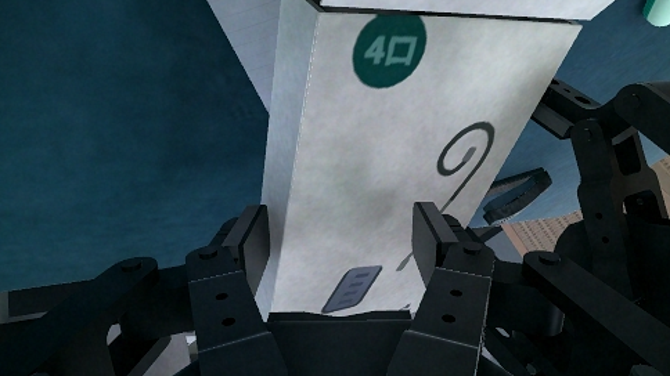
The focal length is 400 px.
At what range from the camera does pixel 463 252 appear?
0.358ft

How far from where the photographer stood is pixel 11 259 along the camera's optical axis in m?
0.245

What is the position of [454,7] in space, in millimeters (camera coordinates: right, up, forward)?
(33, 50, 111)

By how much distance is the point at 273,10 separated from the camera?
169mm

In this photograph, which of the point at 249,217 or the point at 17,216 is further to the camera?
the point at 17,216

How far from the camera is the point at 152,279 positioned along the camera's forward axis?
0.105m

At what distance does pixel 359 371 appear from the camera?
71 mm

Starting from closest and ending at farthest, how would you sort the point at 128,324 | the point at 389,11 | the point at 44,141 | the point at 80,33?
the point at 128,324 < the point at 389,11 < the point at 80,33 < the point at 44,141

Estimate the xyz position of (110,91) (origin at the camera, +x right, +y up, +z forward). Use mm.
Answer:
(-97, 42, 176)

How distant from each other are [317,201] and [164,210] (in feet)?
0.537

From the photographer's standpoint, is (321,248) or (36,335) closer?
(36,335)

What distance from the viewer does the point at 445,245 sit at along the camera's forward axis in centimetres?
11.8

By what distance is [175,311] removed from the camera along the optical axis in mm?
107

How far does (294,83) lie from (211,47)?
8.3cm

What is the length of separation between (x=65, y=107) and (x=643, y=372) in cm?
20.8

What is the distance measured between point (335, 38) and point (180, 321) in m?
0.085

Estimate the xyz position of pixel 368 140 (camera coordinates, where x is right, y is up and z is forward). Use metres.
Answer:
(0.011, 0.016, 0.133)

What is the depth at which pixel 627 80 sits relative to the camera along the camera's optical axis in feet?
1.303

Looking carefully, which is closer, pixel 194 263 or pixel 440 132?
pixel 194 263

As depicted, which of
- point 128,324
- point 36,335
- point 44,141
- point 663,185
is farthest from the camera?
point 663,185

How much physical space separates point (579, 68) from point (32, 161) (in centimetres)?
38.3

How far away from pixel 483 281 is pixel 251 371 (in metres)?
0.052

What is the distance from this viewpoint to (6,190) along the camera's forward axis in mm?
199
